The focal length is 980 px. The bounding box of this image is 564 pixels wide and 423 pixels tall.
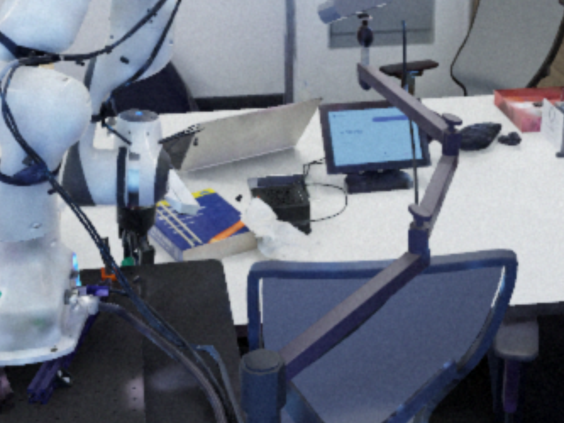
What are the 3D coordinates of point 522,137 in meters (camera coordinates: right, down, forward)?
(0.668, -0.204, 2.668)

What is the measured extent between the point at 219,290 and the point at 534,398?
1498 mm

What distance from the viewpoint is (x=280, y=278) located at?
152.6 cm

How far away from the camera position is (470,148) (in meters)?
2.543

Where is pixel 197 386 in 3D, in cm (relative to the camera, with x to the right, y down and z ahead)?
(-12.0, 24.9, 143.0)

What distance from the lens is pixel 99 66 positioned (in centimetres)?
161.6

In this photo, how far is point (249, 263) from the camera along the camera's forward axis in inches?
80.92

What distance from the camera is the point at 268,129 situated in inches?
96.87

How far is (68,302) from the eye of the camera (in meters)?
1.463

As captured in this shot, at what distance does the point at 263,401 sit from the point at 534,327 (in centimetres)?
115.3

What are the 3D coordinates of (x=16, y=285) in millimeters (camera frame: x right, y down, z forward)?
(-376, 103, 1423)

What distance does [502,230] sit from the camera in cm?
216.4

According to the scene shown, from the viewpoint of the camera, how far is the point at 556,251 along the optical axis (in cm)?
207.4

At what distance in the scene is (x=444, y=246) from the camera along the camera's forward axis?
210.5cm

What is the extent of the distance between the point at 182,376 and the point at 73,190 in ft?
1.272
